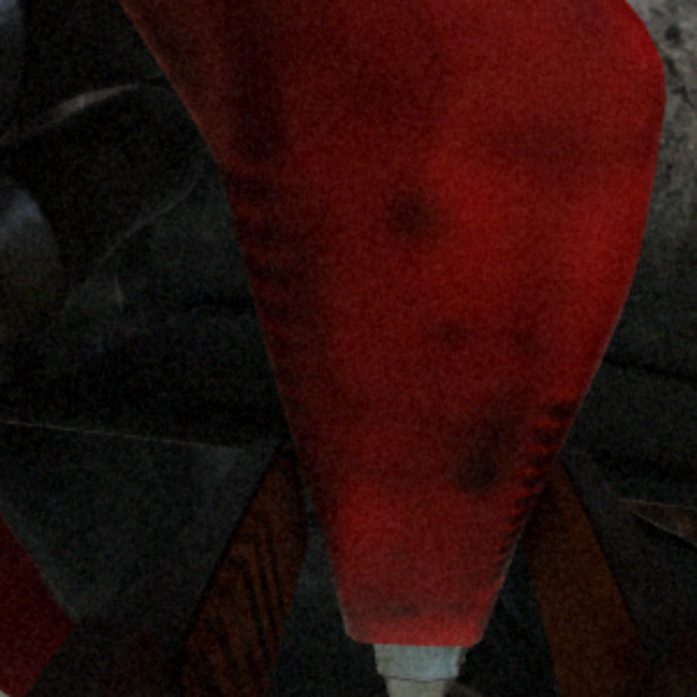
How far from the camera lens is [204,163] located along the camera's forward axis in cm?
24.0

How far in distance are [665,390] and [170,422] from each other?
0.748ft

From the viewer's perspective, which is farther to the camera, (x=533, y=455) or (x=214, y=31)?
(x=533, y=455)

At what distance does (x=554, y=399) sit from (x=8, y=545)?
0.309 metres

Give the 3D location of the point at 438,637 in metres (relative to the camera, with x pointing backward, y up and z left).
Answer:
(-0.081, -0.049, -0.015)

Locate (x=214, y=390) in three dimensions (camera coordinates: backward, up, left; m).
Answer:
(-0.186, -0.014, 0.048)

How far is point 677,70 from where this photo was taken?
0.583 feet

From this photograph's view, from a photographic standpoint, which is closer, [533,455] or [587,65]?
[587,65]

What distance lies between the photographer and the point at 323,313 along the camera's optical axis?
1.68 inches

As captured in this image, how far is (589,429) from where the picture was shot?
0.592ft

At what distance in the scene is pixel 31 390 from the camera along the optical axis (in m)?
0.164

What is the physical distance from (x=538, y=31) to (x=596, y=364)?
2.9cm

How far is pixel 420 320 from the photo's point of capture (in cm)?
4.2

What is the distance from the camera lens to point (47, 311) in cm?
14.9

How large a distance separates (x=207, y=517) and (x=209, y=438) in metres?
0.101

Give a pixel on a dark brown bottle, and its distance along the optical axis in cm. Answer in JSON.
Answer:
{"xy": [68, 214], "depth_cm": 14.3}

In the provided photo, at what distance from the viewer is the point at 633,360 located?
264 mm
